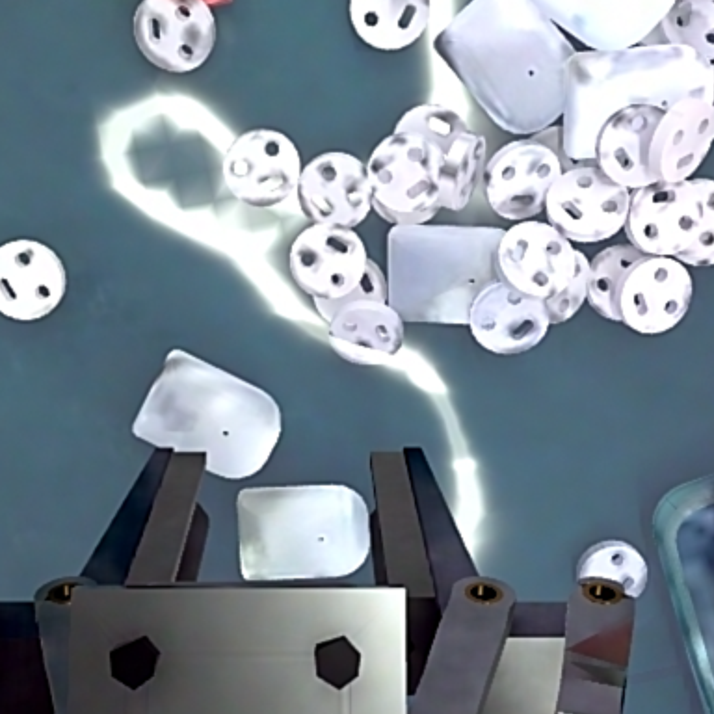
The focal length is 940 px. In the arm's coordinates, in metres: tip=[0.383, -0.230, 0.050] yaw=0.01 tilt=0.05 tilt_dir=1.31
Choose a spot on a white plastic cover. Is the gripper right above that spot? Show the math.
White plastic cover: pixel (428, 281)
Spot straight below the gripper: (289, 468)
Error right in the image: about 0.032 m
Error up in the image: about 0.047 m
Image right, in the arm's axes = (cos(yaw), sin(yaw)) = (cos(0.01), sin(0.01)) = (1.000, 0.010)
Image up, in the arm's axes = (-sin(yaw), cos(yaw)) = (-0.010, 1.000)
Move = error right * image right + error up * image up = 0.032 * (1.000, 0.010) + 0.047 * (-0.010, 1.000) = (0.032, 0.047) m
Target = tip + move = (0.383, -0.230) + (0.032, 0.047) = (0.415, -0.183) m
Length of the move = sqrt(0.032^2 + 0.047^2) = 0.057 m
Lined up (within 0.02 m)? 0.057 >= 0.02, so no
